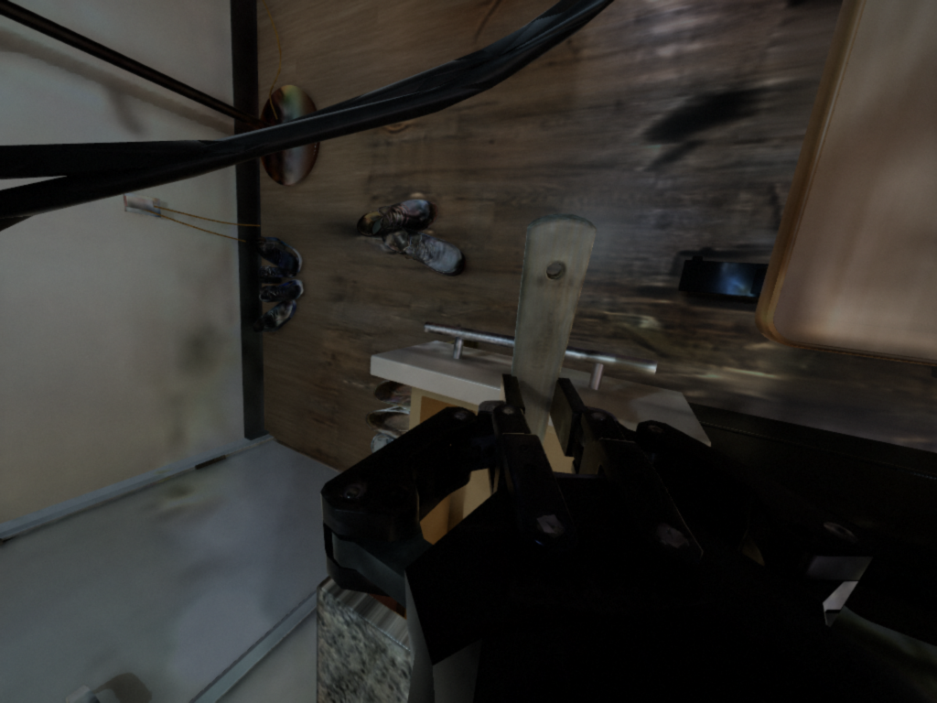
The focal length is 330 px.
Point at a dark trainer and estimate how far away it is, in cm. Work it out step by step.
Location: (267, 250)
Edge pixels: (256, 240), (301, 266)
Apparent size = √((301 - 256)² + (266 - 240)²) = 52 px
Physical size ≈ 24.0 cm
Depth = focal length × physical size / apparent size = 330 × 24.0 / 52 = 152.3 cm
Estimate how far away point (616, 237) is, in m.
0.919
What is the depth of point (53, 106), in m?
1.012
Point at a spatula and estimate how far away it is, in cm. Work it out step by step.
Location: (542, 341)
Edge pixels: (517, 319), (569, 332)
Apparent size = √((569 - 517)² + (332 - 319)²) = 54 px
Physical size ≈ 2.5 cm
Depth = focal length × physical size / apparent size = 330 × 2.5 / 54 = 15.3 cm
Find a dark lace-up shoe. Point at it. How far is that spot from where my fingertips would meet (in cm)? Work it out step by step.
Where the fingertips would meet: at (532, 394), depth ≈ 17.1 cm
Dark lace-up shoe: at (371, 221), depth ≈ 124.9 cm
Ahead = object depth - fingertip depth = 124.9 - 17.1 = 107.8 cm
Right of the fingertips ≈ -40.1 cm
Down from the fingertips ≈ -51.5 cm
Distance = √(ahead² + right² + down²) = √(107.8² + (-40.1)² + (-51.5)²) = 126.0 cm
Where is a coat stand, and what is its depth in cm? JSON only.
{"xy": [301, 102], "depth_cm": 135.2}
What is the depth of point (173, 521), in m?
1.181
